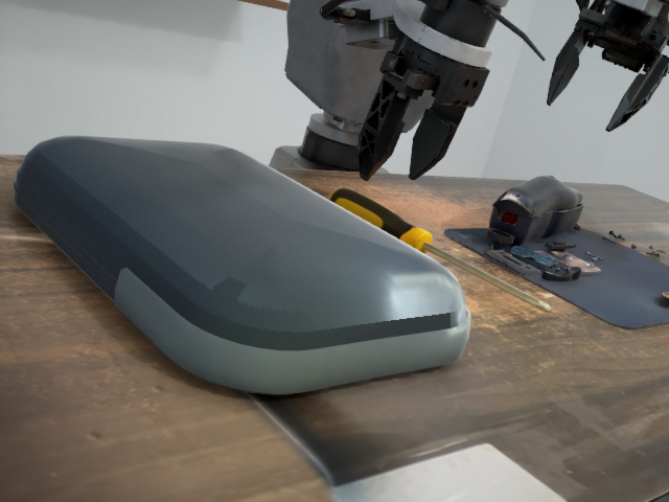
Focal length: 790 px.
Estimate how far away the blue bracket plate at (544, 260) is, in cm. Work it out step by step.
Actual span: about 3.6 cm
Opposite edges: (512, 247), (553, 263)
Span in pixels = sqrt((553 - 512)^2 + (263 - 247)^2) = 44 px
Distance = focal length * actual span / span in pixels = 790 * 3.6 / 44 = 64.6 cm
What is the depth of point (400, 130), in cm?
54.1
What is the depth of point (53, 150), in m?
0.46
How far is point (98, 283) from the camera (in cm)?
39.0
